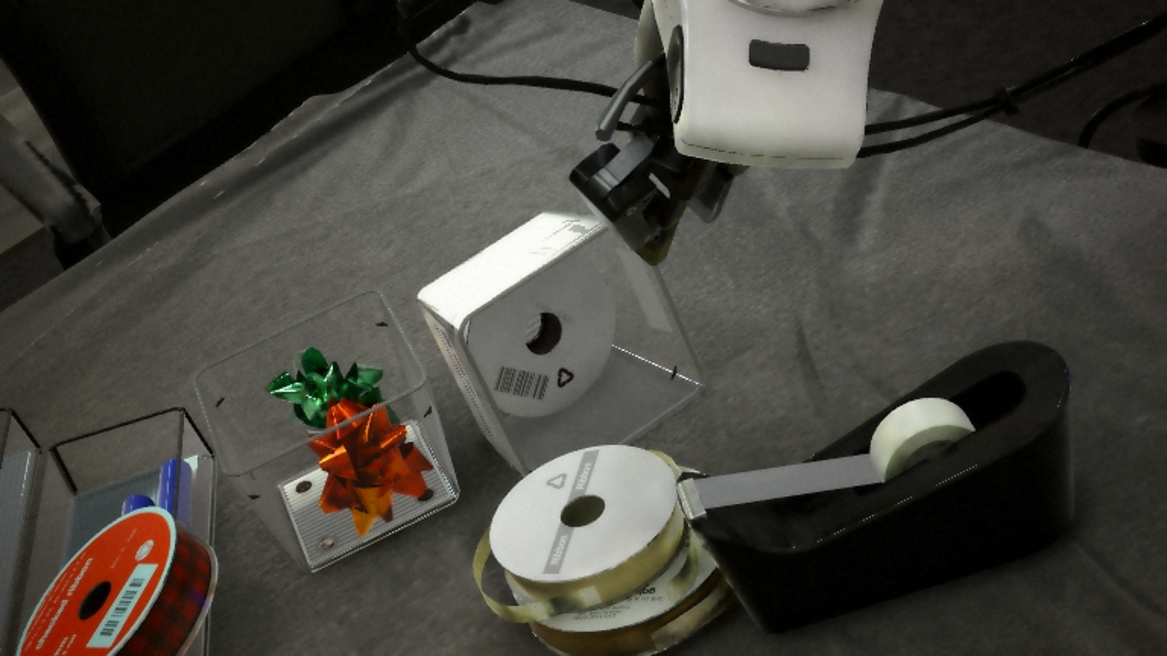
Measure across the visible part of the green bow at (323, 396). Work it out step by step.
True size ~ 3.2 cm
Opposite edges: (315, 426), (334, 361)
Size in the image = sqrt((334 - 315)**2 + (426 - 361)**2) = 68 px
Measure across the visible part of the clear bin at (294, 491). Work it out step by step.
True size ~ 9.7 cm
Opposite edges: (231, 482), (429, 384)
Size in the image = sqrt((429 - 231)**2 + (482 - 384)**2) = 221 px
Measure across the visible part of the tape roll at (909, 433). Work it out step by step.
True size ~ 4.0 cm
Opposite edges: (870, 454), (963, 411)
Size in the image = sqrt((963 - 870)**2 + (454 - 411)**2) = 102 px
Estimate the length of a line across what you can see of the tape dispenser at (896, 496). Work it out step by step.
True size ~ 14.6 cm
Opposite edges: (719, 570), (1071, 425)
Size in the image = sqrt((1071 - 719)**2 + (570 - 425)**2) = 381 px
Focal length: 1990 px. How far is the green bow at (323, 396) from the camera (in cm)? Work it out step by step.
Distance = focal length * true size / size in the image = 1990 * 3.2 / 68 = 93.6 cm
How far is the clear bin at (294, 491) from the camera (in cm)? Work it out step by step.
Distance = focal length * true size / size in the image = 1990 * 9.7 / 221 = 87.3 cm
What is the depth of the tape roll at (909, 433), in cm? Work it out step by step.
Distance = focal length * true size / size in the image = 1990 * 4.0 / 102 = 78.0 cm
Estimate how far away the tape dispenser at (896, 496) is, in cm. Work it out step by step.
Distance = focal length * true size / size in the image = 1990 * 14.6 / 381 = 76.3 cm
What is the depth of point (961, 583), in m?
0.789
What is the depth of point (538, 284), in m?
0.940
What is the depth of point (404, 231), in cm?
115.8
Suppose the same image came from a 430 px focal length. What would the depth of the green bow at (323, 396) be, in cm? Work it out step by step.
Distance = focal length * true size / size in the image = 430 * 3.2 / 68 = 20.2 cm
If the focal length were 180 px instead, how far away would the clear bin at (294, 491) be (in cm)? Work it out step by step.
Distance = focal length * true size / size in the image = 180 * 9.7 / 221 = 7.9 cm
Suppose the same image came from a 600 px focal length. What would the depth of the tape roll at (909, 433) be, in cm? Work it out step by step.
Distance = focal length * true size / size in the image = 600 * 4.0 / 102 = 23.5 cm
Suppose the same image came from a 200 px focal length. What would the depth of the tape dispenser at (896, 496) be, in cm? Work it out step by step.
Distance = focal length * true size / size in the image = 200 * 14.6 / 381 = 7.7 cm
